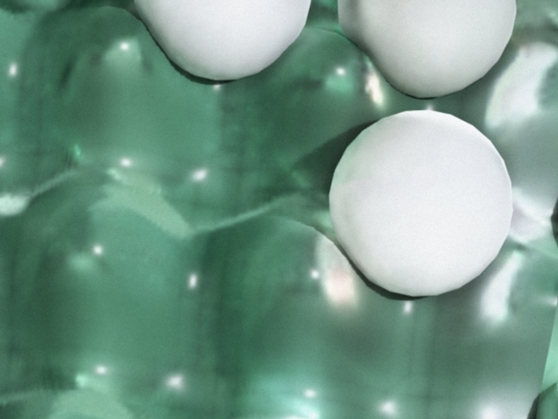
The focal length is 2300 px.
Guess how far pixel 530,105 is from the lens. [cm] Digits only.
53.1
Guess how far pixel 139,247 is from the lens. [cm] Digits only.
53.3
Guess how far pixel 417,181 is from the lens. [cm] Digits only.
51.0
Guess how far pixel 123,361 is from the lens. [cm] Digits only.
54.6
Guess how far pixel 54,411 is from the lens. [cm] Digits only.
53.1
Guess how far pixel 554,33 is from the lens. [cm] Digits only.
55.8
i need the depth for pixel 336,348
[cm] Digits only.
53.6
